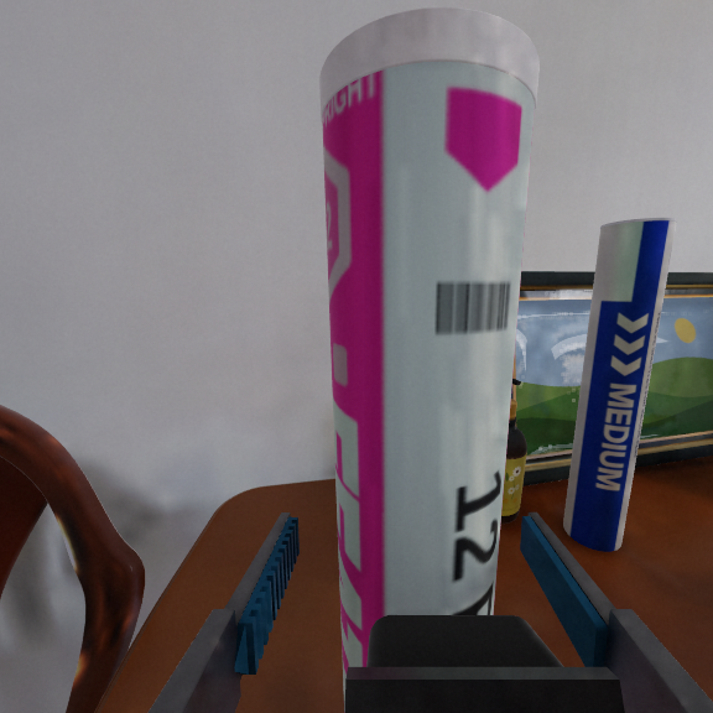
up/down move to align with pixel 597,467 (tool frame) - down 0.100 m
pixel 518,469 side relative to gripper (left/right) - right
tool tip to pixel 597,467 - 0.374 m
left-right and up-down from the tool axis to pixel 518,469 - right 0.171 m, down 0.125 m
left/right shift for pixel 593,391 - right 0.241 m
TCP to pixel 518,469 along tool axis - 0.303 m
